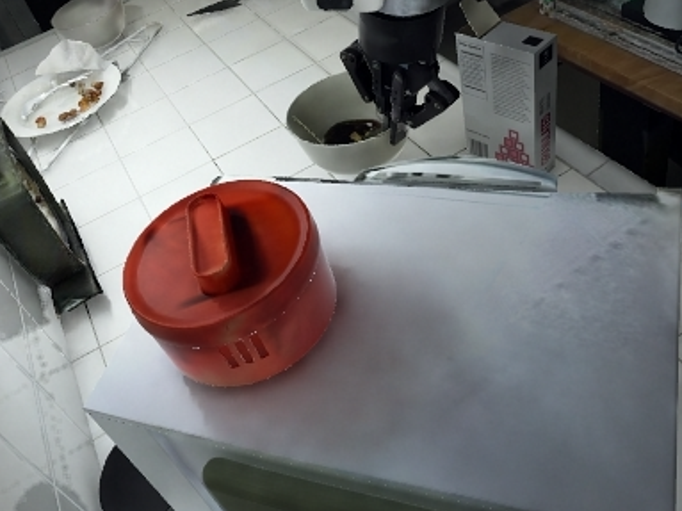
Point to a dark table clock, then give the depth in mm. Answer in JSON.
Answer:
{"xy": [40, 250], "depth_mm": 700}

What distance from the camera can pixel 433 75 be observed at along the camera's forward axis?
2.021 ft

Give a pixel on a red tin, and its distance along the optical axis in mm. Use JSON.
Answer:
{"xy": [203, 269], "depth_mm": 378}

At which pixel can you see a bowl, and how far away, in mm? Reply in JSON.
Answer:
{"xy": [79, 13], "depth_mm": 1287}

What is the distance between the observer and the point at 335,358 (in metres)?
0.41

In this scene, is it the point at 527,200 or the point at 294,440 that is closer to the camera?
the point at 294,440

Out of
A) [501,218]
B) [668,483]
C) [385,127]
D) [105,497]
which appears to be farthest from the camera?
[385,127]

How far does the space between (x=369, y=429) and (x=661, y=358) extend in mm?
158

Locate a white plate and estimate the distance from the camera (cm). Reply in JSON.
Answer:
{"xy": [34, 109], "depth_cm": 111.2}

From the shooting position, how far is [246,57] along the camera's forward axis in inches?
43.49

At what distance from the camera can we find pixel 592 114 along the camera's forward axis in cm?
225.7

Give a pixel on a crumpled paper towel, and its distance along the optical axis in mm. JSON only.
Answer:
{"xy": [66, 50], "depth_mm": 1080}

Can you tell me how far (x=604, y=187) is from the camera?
2.408ft

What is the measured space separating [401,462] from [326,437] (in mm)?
44

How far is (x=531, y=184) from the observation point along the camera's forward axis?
470 mm

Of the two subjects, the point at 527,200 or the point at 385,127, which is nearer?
the point at 527,200

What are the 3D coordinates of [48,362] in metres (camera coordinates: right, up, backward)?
(-0.278, -0.102, -0.636)

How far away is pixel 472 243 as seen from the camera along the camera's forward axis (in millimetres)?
442

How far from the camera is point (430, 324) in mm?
407

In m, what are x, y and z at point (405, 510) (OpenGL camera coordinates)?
(0.033, -0.133, -0.358)

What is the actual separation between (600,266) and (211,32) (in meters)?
0.97

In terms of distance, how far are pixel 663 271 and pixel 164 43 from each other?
103.3 cm
